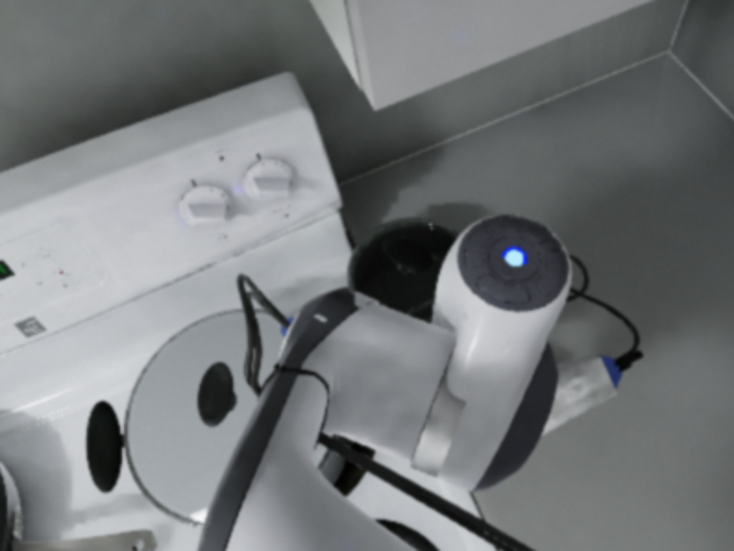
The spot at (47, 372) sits 80cm from the camera.
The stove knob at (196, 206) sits 66cm from the camera.
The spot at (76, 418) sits 81cm from the camera.
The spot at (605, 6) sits 38cm from the camera.
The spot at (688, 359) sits 74cm from the camera.
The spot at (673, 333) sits 76cm from the camera.
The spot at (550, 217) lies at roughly 86cm from the camera.
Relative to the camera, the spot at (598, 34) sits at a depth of 88cm.
